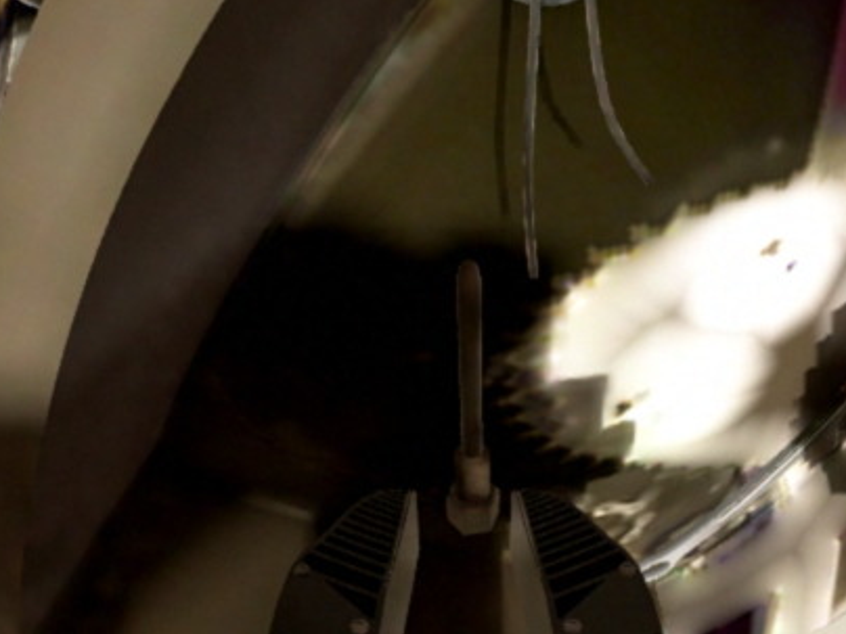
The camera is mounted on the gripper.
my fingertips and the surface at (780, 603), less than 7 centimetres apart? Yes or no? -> no
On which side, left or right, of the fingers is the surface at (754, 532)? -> right
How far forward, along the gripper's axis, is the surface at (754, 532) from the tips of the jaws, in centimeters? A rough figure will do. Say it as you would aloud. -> five centimetres
